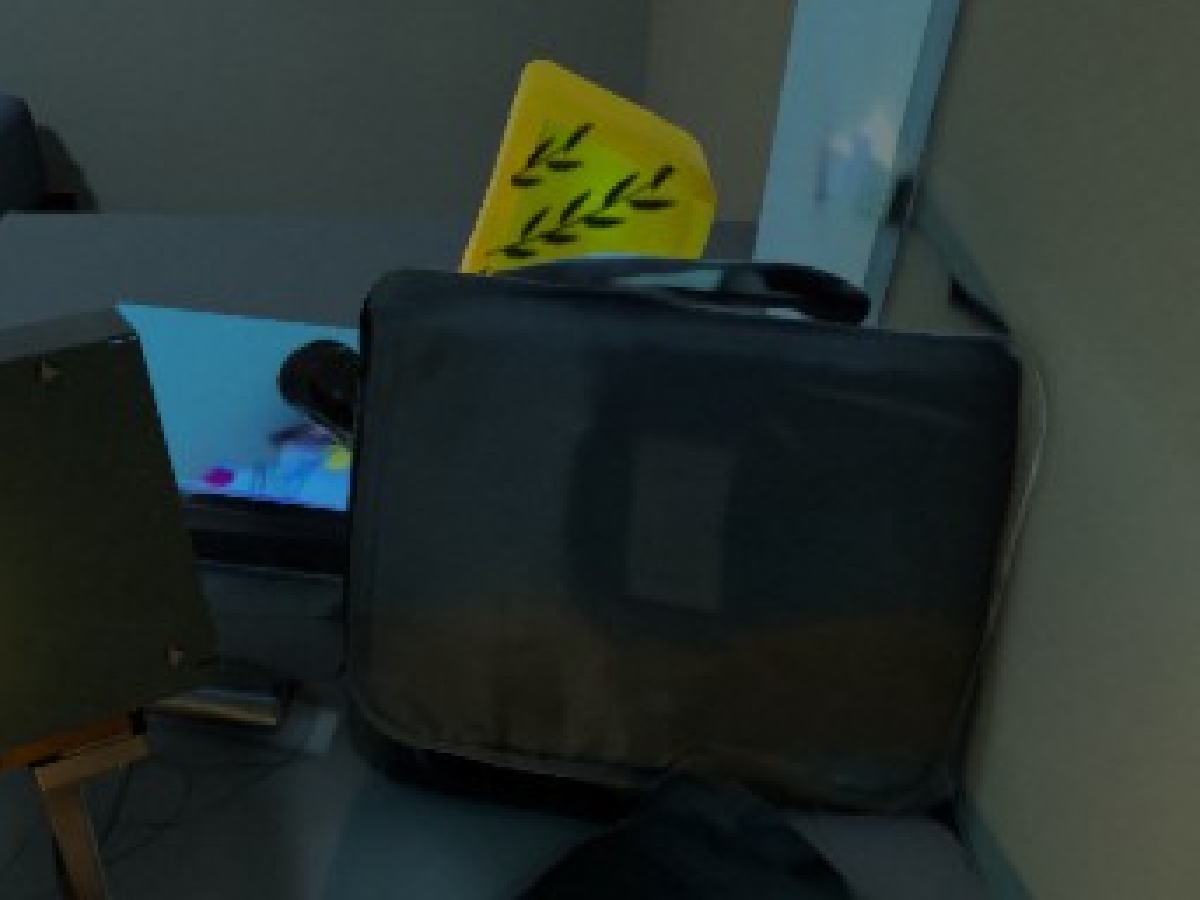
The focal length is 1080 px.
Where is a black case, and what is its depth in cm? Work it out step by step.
Pixel: (781, 593)
Edge pixels: (350, 485), (1003, 560)
Size in the image = sqrt((1003 - 350)^2 + (560 - 485)^2) = 657 px
Real size: about 25.6 cm
Distance from the camera = focal length * real size / size in the image = 1080 * 25.6 / 657 = 42.1 cm
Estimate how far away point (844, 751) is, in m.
0.436
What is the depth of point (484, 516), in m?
0.435
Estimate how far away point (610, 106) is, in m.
0.577
